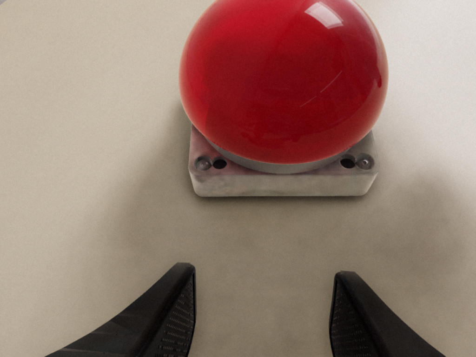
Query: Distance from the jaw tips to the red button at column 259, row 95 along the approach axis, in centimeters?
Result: 3.3cm
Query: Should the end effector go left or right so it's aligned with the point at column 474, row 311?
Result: right
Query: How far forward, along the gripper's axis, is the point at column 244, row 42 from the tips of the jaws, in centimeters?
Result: 4.0cm
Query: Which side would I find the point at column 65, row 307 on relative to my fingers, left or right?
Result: left
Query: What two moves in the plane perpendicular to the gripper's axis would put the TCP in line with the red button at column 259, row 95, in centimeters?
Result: left 0.3cm, then up 5.7cm
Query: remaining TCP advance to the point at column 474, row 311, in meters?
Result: 0.035m
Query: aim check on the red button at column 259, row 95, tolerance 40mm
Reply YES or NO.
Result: NO
